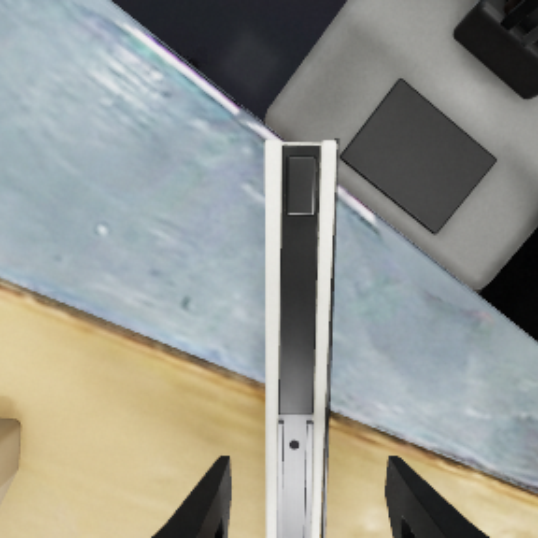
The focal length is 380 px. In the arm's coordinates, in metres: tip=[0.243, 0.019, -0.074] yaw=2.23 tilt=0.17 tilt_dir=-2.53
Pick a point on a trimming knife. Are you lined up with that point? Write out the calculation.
Trimming knife: at (307, 238)
Where the gripper would land: (307, 464)
Offset right in the image: about -0.001 m
Offset up in the image: about 0.066 m
Image right, in the arm's axes = (cos(yaw), sin(yaw)) = (cos(2.23), sin(2.23)) = (-0.612, 0.790)
Image up, in the arm's axes = (-sin(yaw), cos(yaw)) = (-0.790, -0.612)
Move = offset right * image right + offset up * image up = -0.001 * (-0.612, 0.790) + 0.066 * (-0.790, -0.612) = (-0.052, -0.041) m
Goal = tip + move = (0.243, 0.019) + (-0.052, -0.041) = (0.191, -0.022) m
Distance to move = sqrt((-0.052)^2 + (-0.041)^2) = 0.066 m
Lined up (within 0.02 m)? 0.066 >= 0.02, so no
